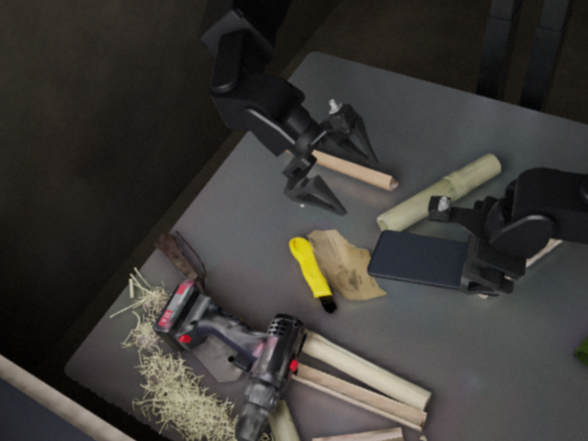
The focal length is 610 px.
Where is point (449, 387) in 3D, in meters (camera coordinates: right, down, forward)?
(0.225, 0.241, 0.884)

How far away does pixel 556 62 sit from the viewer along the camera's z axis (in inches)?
48.79

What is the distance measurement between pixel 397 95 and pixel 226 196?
1.360ft

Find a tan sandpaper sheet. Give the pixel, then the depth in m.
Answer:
(347,258), 1.033 m

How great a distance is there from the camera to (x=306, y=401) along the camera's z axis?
89.6 cm

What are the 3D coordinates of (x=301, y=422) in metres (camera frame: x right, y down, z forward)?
(0.010, 0.291, 0.878)

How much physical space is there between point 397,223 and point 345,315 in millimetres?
181

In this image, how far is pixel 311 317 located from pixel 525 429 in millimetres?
347

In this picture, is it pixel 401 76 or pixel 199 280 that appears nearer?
pixel 199 280

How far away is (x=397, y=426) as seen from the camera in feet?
2.819

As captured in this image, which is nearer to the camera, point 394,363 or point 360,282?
point 394,363

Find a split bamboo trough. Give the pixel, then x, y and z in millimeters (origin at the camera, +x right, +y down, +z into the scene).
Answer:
[414,416], at (169, 275, 856)

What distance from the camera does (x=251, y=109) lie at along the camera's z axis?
81.0cm

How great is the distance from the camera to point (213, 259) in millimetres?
1067

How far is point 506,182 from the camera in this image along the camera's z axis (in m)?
1.091

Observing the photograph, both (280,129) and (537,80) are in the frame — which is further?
(537,80)

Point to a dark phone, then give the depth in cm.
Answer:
[403, 253], 88.4 cm

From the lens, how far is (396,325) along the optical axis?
3.119ft

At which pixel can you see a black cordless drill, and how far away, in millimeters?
(269, 360), 850 millimeters

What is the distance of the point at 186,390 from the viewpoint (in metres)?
0.881

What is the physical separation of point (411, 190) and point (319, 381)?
39.6cm

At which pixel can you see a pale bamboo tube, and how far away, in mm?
[467, 182], 1056 mm
